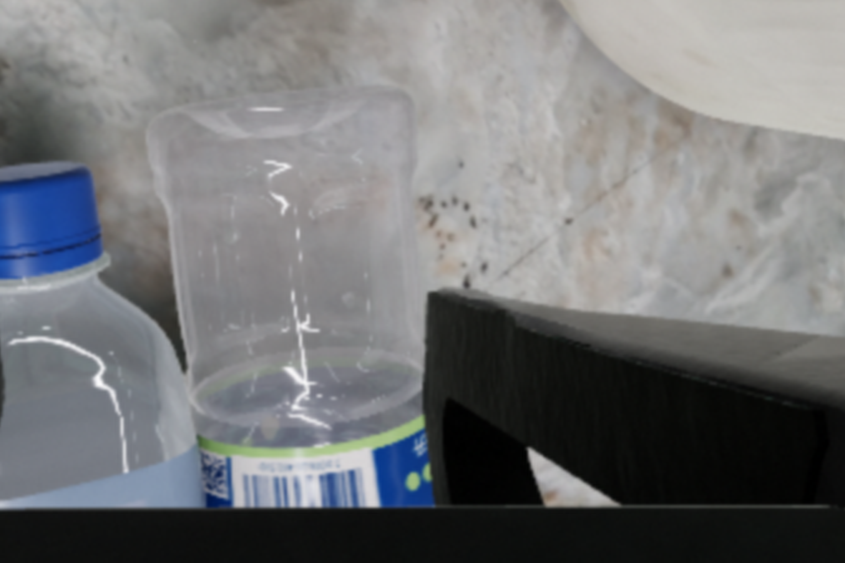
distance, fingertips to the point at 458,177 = 8.1 inches
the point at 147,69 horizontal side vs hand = left
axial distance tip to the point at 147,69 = 6.5 inches
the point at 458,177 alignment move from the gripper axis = right: 2.2 inches; down: 1.9 inches
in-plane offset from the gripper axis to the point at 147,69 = left: 1.1 inches; down: 0.4 inches
